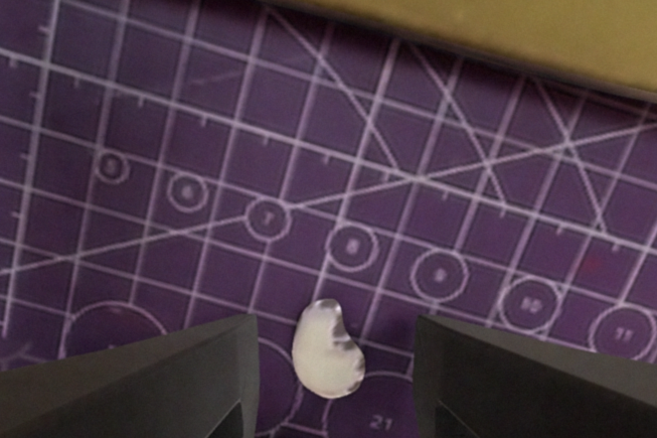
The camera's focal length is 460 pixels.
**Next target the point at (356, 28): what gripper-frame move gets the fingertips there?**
Right: 3 mm; up: 50 mm; forward: 9 mm

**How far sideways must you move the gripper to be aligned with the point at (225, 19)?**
Left: 17 mm

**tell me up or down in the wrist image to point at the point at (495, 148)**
Up

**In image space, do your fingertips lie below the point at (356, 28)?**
Yes

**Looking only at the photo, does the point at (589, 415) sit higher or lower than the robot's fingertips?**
Lower

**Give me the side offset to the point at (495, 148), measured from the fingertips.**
Right: 25 mm

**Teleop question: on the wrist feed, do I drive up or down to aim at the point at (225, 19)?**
Up

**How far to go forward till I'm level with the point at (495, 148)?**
Approx. 8 mm

